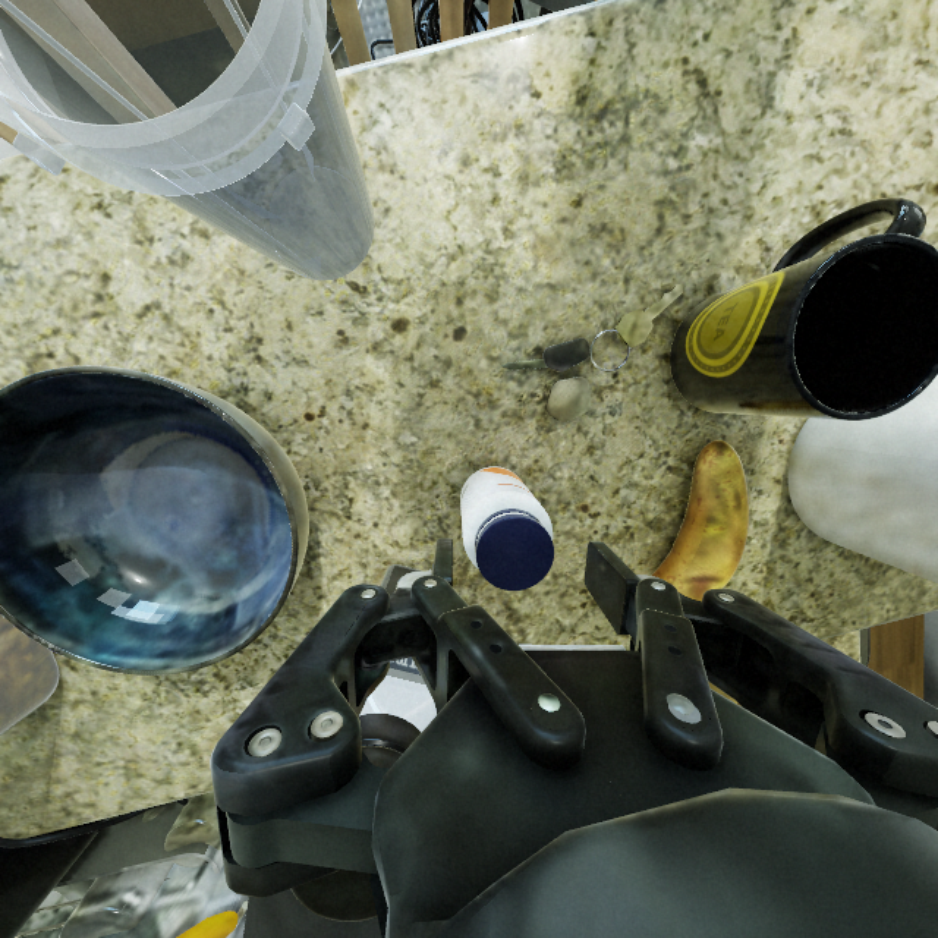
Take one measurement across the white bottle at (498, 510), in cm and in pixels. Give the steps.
Physical size ≈ 4.3 cm
Opposite edges: (461, 524), (534, 497)
Apparent size = sqrt((534 - 461)^2 + (524 - 497)^2) = 78 px
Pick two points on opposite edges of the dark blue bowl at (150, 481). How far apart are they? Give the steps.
Physical size ≈ 18.2 cm
Opposite edges: (154, 375), (154, 675)
Apparent size = 675 - 375 = 300 px
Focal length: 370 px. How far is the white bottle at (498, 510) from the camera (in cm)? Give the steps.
Depth = focal length * physical size / apparent size = 370 * 4.3 / 78 = 20.4 cm
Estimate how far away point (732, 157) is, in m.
0.243
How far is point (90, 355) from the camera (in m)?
0.250
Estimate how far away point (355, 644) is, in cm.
9.2
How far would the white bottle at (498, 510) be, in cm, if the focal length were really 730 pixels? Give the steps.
Depth = focal length * physical size / apparent size = 730 * 4.3 / 78 = 40.2 cm
